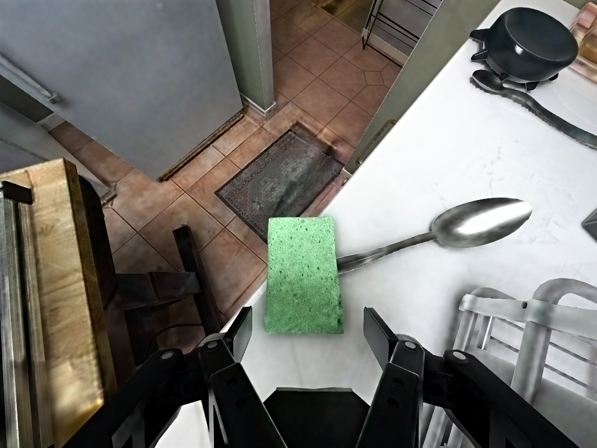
the metal utensil at column 460, row 231 distance from lens = 21 centimeters.
the black round kitchenware at column 530, row 55 distance from lens = 25 centimeters.
the dark grey utensil at column 497, row 87 distance from lens = 28 centimeters.
the metal dish rack at column 539, row 312 distance from lens = 11 centimeters.
the point at column 257, row 8 distance from lens = 81 centimeters.
the point at column 146, row 200 distance from lens = 112 centimeters.
